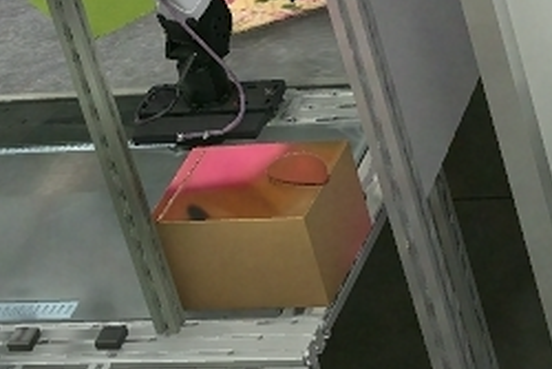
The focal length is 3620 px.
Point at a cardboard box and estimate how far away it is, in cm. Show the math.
Location: (239, 237)
Endpoints: (258, 143), (267, 309)
Size in pixels = sqrt((267 - 258)^2 + (309 - 143)^2) = 166 px
True size ≈ 21.4 cm
Distance from the camera = focal length * true size / size in pixels = 3620 * 21.4 / 166 = 466.7 cm
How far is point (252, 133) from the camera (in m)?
4.74
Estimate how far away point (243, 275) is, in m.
4.37
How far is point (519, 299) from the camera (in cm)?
565.9
